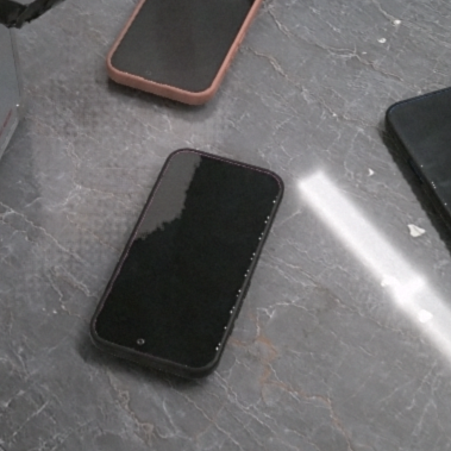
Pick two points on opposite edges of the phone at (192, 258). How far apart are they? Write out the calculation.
Physical size ≈ 7.0 cm
Edges: (134, 236), (245, 279)
Size in the image = √((245 − 134)² + (279 − 236)²) = 119 px
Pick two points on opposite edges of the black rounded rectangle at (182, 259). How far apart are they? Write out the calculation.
Physical size ≈ 7.7 cm
Edges: (128, 238), (250, 285)
Size in the image = √((250 − 128)² + (285 − 238)²) = 131 px
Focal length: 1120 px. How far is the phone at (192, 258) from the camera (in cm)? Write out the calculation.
Depth = focal length × physical size ÷ size in the image = 1120 × 7.0 ÷ 119 = 65.9 cm
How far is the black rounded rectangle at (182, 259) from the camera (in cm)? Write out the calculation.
Depth = focal length × physical size ÷ size in the image = 1120 × 7.7 ÷ 131 = 65.8 cm
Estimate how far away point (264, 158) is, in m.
0.70
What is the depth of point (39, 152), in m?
0.70
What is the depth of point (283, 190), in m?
0.67
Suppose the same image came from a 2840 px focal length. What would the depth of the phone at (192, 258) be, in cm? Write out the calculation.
Depth = focal length × physical size ÷ size in the image = 2840 × 7.0 ÷ 119 = 167.1 cm
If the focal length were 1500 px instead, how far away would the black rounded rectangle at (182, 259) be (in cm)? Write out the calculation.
Depth = focal length × physical size ÷ size in the image = 1500 × 7.7 ÷ 131 = 88.2 cm
